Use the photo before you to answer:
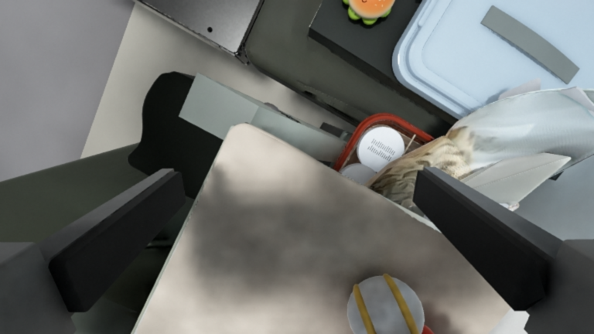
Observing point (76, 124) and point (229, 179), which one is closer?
point (229, 179)

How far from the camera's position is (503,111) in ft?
0.78

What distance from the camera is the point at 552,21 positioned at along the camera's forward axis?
270 millimetres

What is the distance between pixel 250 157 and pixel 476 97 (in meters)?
0.30

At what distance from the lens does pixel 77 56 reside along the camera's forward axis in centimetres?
80.7

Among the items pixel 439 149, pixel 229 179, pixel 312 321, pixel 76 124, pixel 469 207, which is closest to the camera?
pixel 469 207

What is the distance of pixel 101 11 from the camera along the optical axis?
77.7cm

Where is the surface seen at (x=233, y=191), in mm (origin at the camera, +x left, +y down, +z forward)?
(32, 12, 122)

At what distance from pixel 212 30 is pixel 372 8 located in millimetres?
324

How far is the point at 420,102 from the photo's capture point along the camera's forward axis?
0.33 metres

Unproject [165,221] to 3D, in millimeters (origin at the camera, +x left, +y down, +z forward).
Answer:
(41, 17, 74)

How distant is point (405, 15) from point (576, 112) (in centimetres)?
19.1

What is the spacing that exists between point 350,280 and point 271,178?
73 millimetres

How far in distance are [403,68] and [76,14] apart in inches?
41.12

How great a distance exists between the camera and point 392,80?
1.004ft

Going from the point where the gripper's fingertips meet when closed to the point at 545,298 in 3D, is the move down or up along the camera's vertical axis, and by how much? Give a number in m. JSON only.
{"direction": "down", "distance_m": 0.017}

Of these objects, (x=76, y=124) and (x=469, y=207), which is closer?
(x=469, y=207)

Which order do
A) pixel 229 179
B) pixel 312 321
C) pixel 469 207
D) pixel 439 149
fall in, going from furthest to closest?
pixel 439 149
pixel 312 321
pixel 229 179
pixel 469 207

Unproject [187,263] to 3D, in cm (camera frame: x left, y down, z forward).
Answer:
(6.1, 5.3, 13.4)

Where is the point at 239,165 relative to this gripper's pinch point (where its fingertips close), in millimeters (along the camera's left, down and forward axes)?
(29, -8, 32)

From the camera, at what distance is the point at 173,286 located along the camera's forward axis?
0.449ft

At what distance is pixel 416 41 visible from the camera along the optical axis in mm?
270

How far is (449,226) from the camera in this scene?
0.07 m

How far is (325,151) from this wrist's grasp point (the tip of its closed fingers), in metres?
0.23

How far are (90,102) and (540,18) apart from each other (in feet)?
3.77

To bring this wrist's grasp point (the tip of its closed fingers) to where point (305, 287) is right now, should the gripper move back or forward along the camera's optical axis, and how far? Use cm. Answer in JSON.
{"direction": "forward", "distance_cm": 4.9}

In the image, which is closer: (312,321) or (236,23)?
(312,321)
